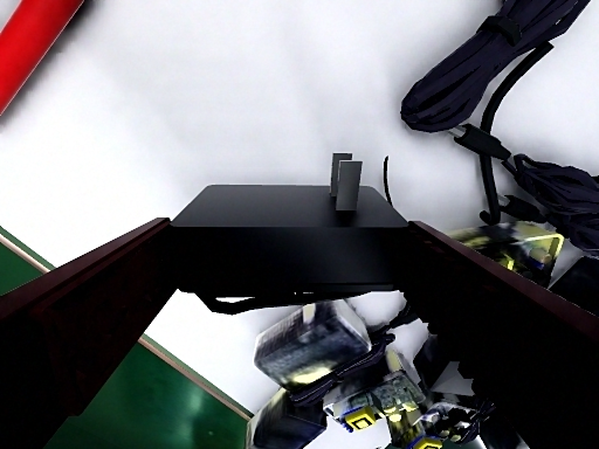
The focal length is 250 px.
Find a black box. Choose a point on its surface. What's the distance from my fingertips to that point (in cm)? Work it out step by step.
Where the fingertips would meet: pixel (291, 252), depth: about 8.0 cm
Black box: pixel (307, 248), depth: about 6.8 cm
Ahead = object depth - fingertip depth = 6.8 - 8.0 = -1.2 cm
Right of the fingertips: about 0.5 cm
Down from the fingertips: about -0.2 cm
Total distance = sqrt(ahead^2 + right^2 + down^2) = sqrt((-1.2)^2 + 0.5^2 + (-0.2)^2) = 1.3 cm
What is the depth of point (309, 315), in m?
0.155
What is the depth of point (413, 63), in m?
0.110
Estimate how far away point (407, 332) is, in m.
0.184
